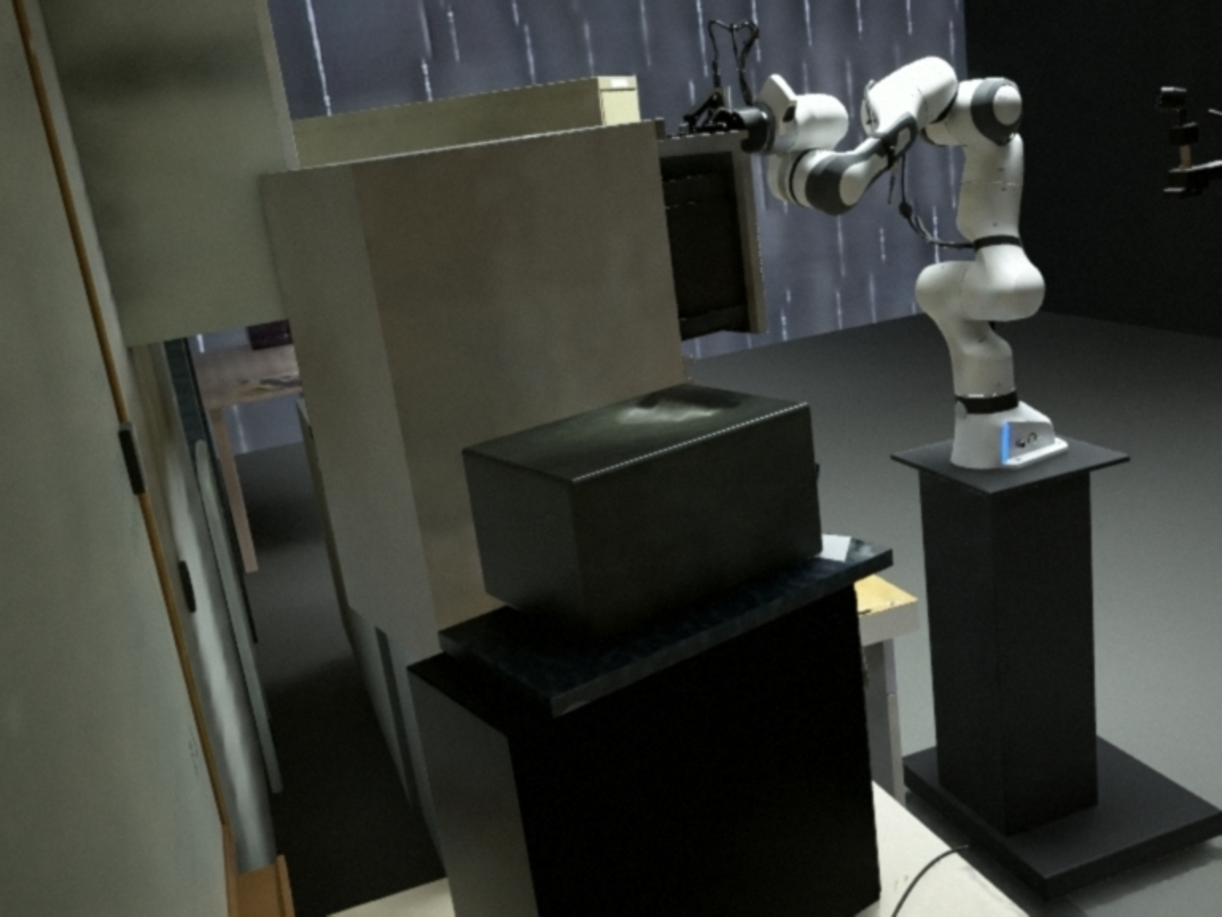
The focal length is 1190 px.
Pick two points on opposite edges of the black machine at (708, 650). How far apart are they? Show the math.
Physical span ≈ 43.3 cm
Endpoints: (442, 650), (863, 650)
Span in the image = 863 − 442 = 421 px
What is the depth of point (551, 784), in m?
1.040
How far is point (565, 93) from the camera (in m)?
2.230
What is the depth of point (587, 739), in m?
1.055
